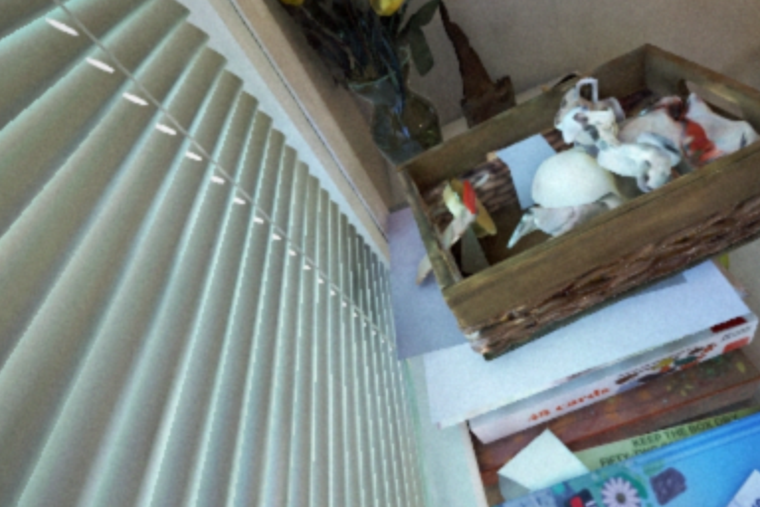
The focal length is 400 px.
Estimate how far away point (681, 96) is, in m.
0.40
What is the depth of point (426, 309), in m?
0.43
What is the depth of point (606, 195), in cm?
34.6
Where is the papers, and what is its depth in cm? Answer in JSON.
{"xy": [472, 375], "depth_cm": 36.6}
